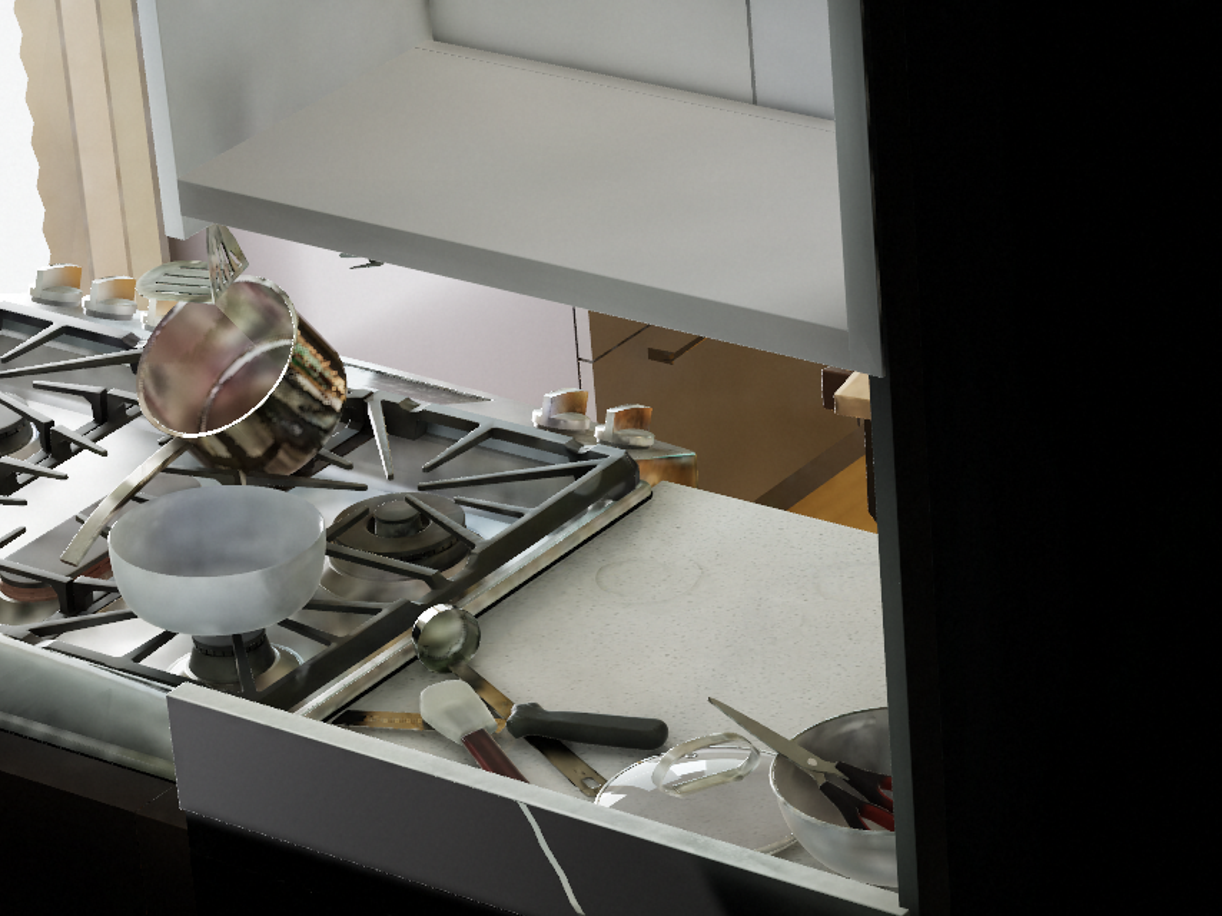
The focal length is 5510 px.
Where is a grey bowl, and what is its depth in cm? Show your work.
Position in the image: (192, 567)
Edge pixels: (110, 560), (324, 560)
Span in pixels = 324 − 110 = 214 px
Actual span ≈ 17.3 cm
Distance from the camera = focal length × actual span / span in pixels = 5510 × 17.3 / 214 = 445.4 cm
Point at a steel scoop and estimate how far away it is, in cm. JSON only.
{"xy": [444, 643], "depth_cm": 448.6}
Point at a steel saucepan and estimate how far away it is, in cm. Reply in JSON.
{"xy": [255, 349], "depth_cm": 484.8}
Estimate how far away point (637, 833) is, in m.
4.015
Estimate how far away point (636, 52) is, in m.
4.113
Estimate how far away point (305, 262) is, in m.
6.352
